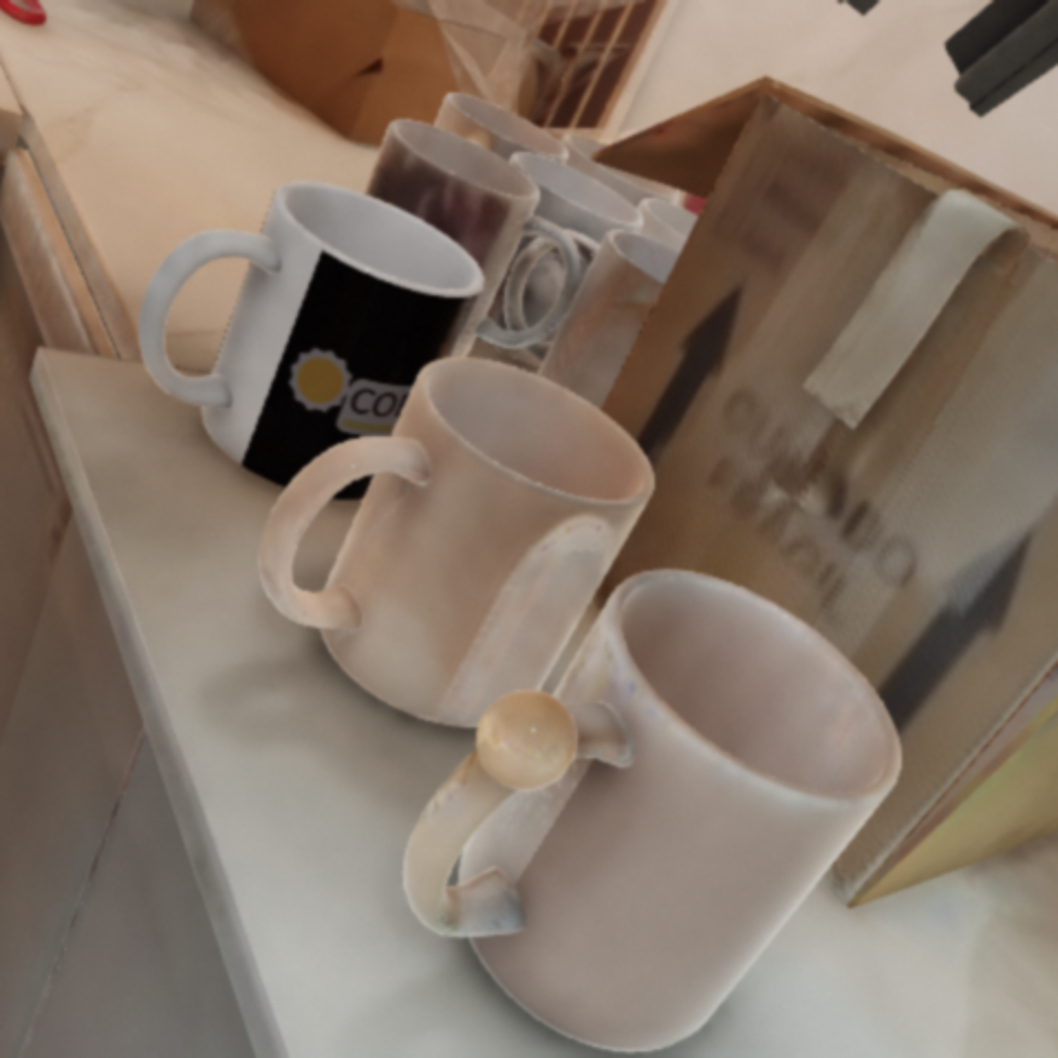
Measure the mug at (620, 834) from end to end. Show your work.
Actual size ≈ 12.3 cm
Edges: (500, 985), (795, 616)
Size in the image = √((795 - 500)² + (985 - 616)²) = 472 px
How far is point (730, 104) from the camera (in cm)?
43.4
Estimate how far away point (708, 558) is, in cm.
43.1
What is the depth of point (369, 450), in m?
0.32
